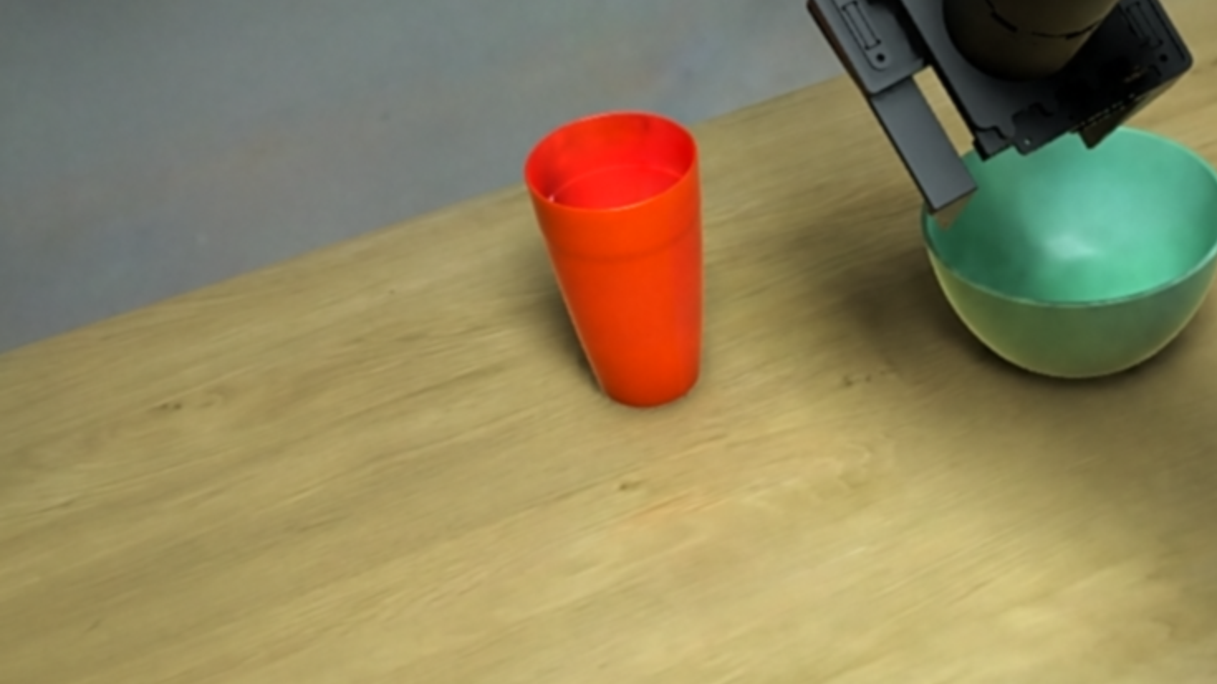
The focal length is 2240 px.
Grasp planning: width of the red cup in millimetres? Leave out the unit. 71
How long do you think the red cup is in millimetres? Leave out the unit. 143
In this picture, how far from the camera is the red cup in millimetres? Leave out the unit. 1019
